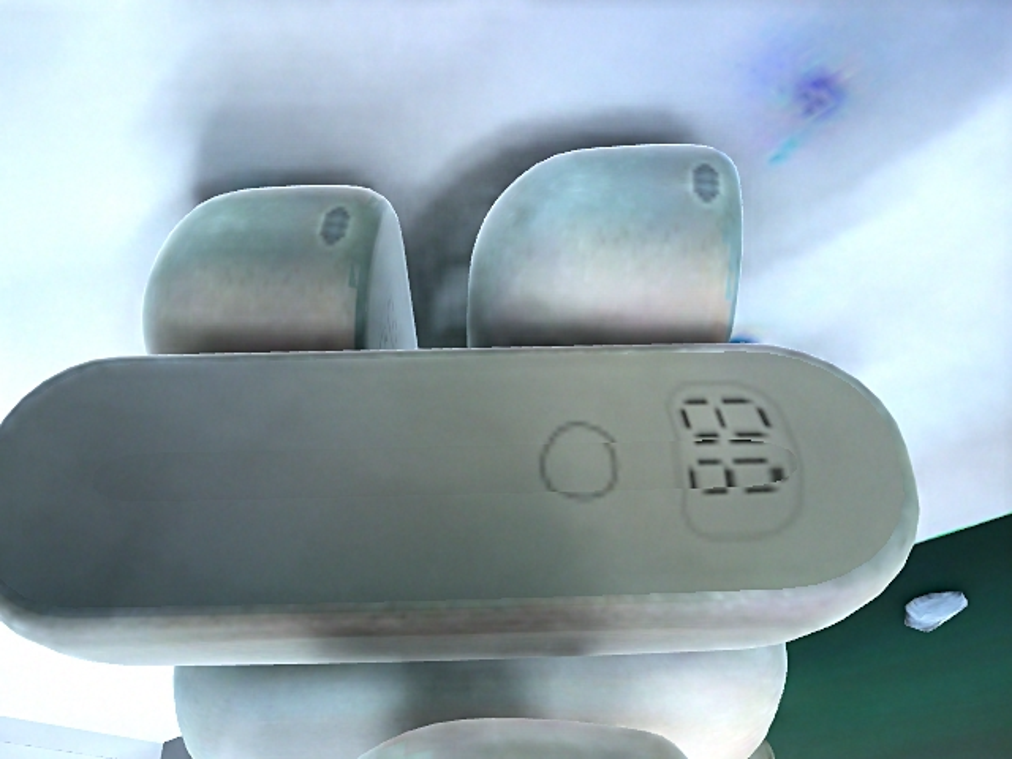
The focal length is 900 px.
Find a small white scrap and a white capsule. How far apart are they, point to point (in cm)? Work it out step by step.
Small white scrap: pixel (951, 604), depth ≈ 29.0 cm
White capsule: pixel (386, 464), depth ≈ 10.2 cm
Gap in the image plane ≈ 17.0 cm
Depth gap = 29.0 − 10.2 = 18.8 cm
Total distance = √(gap in the image plane² + depth gap²) = √(17.0² + 18.8²) = 25.3 cm
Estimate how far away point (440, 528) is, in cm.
9.9
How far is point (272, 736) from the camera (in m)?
0.143
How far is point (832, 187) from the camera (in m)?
0.143
